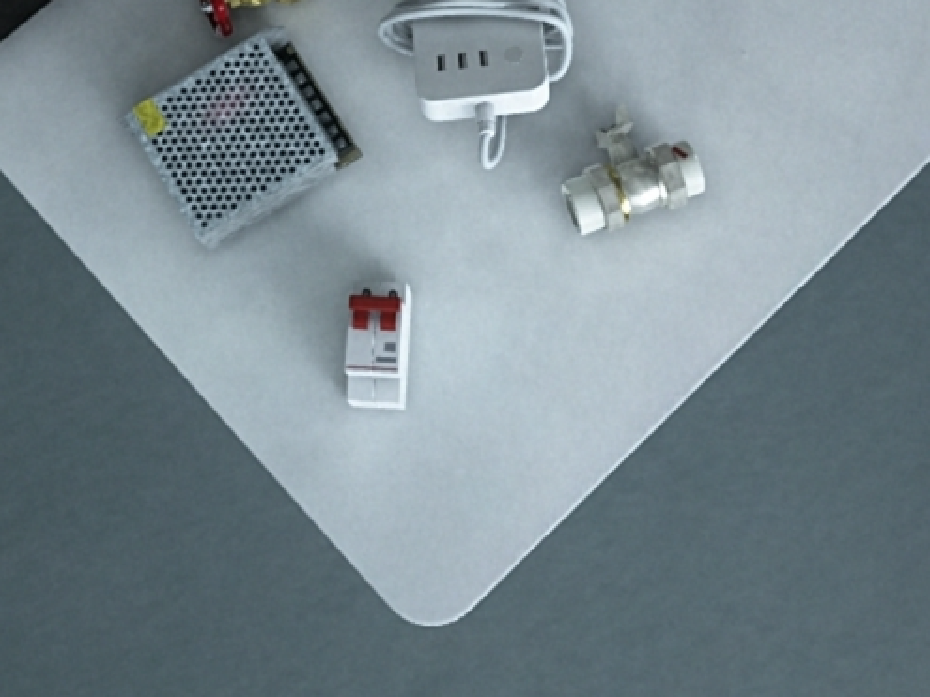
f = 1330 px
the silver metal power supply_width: 0.123 meters
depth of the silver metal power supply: 0.876 meters
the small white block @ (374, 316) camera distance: 0.821 meters
